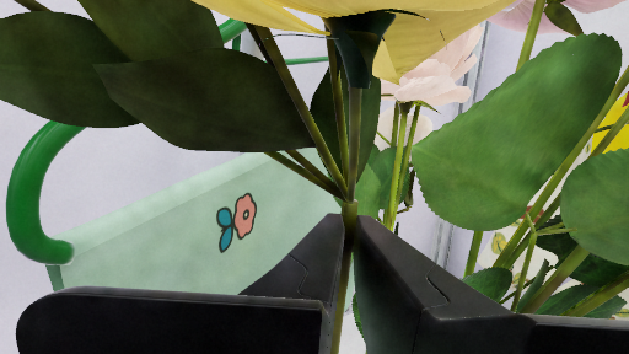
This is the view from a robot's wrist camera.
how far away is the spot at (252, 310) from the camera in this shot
I'd say 33mm.
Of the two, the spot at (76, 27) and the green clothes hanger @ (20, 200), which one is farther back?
The green clothes hanger @ (20, 200) sits farther back.
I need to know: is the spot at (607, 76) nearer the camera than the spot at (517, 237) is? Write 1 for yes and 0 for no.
1
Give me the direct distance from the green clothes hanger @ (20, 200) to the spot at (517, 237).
182mm
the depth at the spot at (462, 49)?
Depth: 173mm.
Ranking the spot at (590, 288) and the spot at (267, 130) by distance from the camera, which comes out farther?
The spot at (590, 288) is more distant.
